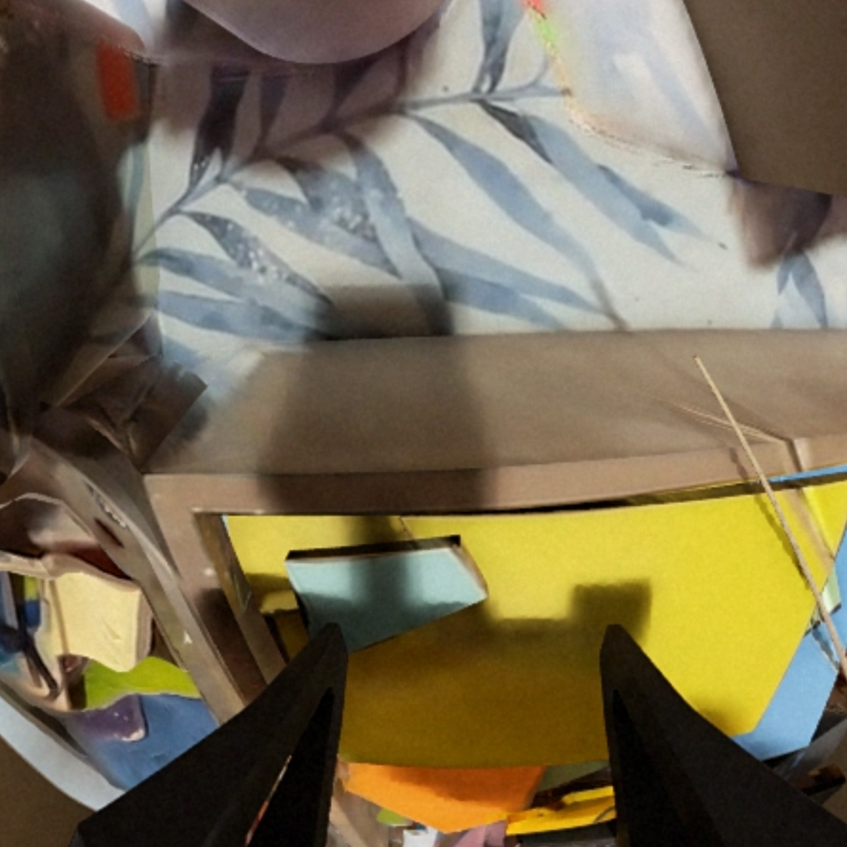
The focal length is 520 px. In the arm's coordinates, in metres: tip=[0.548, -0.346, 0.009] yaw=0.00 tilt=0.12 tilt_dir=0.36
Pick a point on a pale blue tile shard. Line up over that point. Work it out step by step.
Pale blue tile shard: at (436, 579)
Going straight down, the gripper lands at: (468, 610)
Error right in the picture ≈ -0.007 m
Error up in the picture ≈ 0.015 m
Picture right, in the arm's axes = (cos(yaw), sin(yaw)) = (cos(0.00), sin(0.00)) = (1.000, 0.000)
Picture up, in the arm's axes = (-sin(yaw), cos(yaw)) = (0.000, 1.000)
Move = error right × picture right + error up × picture up = -0.007 × (1.000, 0.000) + 0.015 × (0.000, 1.000) = (-0.007, 0.015) m
Goal = tip + move = (0.548, -0.346) + (-0.007, 0.015) = (0.541, -0.331) m
Distance to move = √((-0.007)² + 0.015²) = 0.017 m
Lined up before the move (within 0.02 m)? 0.017 < 0.02, so yes
